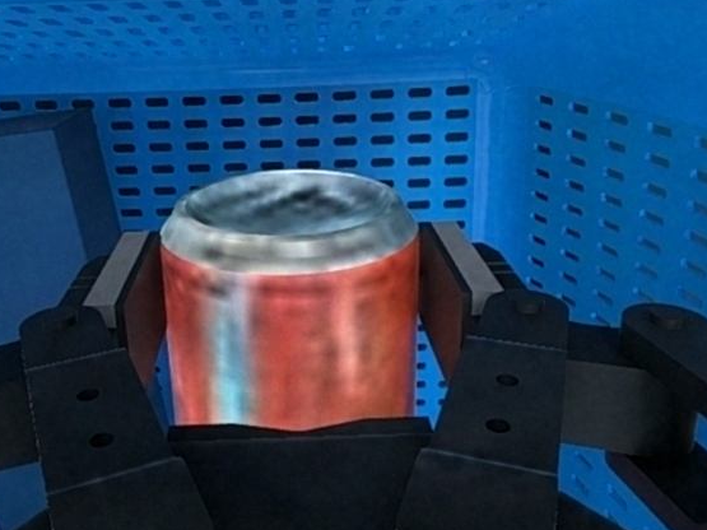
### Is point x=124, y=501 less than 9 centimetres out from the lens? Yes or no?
yes

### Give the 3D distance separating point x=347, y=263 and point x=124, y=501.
Measured in 3D, the distance from point x=347, y=263 to point x=124, y=501 is 80 millimetres.

